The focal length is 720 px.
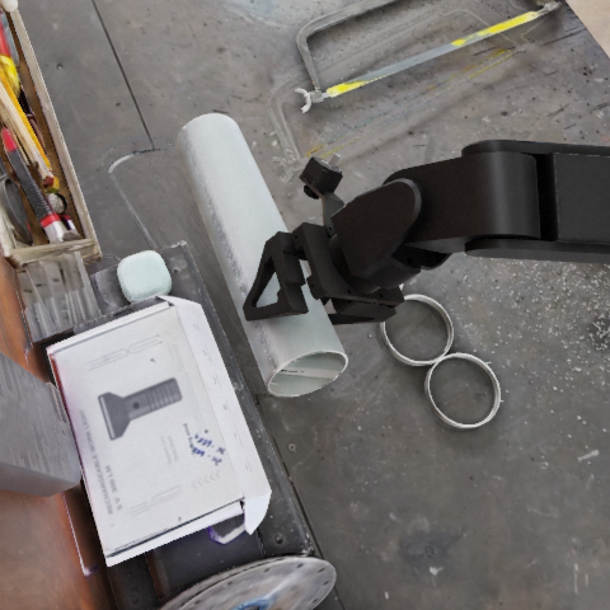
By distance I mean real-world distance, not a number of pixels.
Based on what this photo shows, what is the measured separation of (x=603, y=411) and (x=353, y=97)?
0.451 metres

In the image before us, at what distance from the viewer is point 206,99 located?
894 mm

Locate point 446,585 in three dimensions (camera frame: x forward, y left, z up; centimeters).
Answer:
(76.0, -12.9, -25.8)

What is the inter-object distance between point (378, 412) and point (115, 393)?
30.2cm

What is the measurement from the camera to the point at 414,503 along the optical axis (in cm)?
77.8

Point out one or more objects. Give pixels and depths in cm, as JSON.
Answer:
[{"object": "white cardboard box", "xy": [155, 455], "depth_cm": 59.9}]

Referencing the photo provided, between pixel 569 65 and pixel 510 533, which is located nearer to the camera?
pixel 510 533

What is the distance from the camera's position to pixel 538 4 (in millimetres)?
960

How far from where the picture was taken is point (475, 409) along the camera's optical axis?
80.8 centimetres

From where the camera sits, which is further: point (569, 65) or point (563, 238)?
point (569, 65)

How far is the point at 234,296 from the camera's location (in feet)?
2.194

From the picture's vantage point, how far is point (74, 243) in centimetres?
71.5

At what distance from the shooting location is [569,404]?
0.816m

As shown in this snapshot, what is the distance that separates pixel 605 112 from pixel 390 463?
511 mm

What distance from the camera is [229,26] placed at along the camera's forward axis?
0.929 metres

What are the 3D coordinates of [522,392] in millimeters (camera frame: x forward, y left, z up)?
(817, -225, -85)

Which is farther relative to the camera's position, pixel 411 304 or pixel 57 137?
pixel 411 304

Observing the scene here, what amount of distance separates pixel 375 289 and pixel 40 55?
0.596 m
